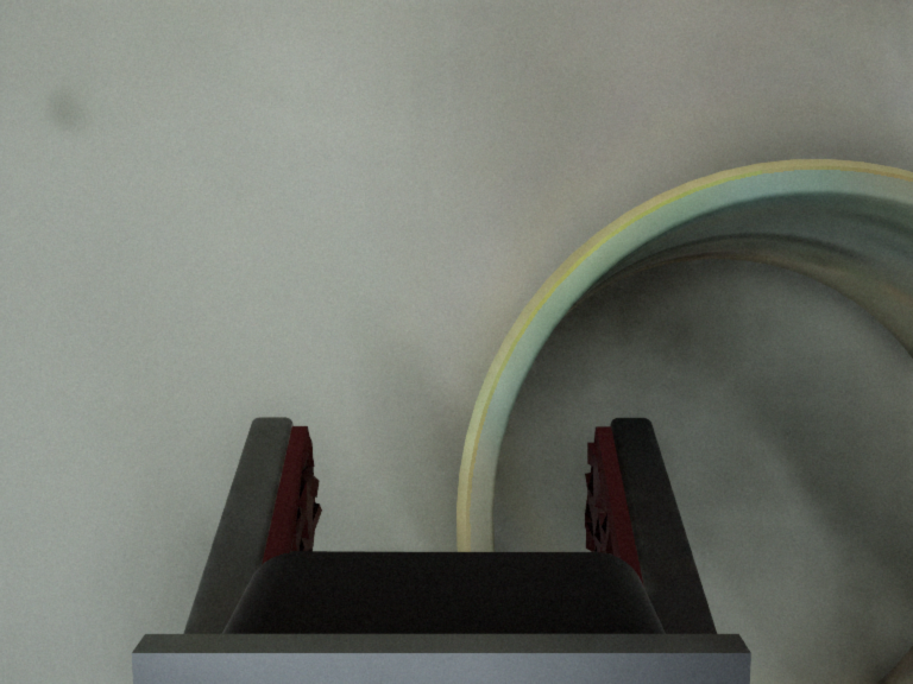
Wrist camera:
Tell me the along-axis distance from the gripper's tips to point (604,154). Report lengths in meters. About 0.067m along the axis.
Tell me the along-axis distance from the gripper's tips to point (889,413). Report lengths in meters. About 0.039m along the axis.
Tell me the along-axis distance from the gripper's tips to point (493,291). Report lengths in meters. About 0.052m along the axis.
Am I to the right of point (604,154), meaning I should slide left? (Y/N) N
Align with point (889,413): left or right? Right, that's it.
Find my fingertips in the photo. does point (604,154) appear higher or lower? In the photo, point (604,154) appears higher than the fingertips.
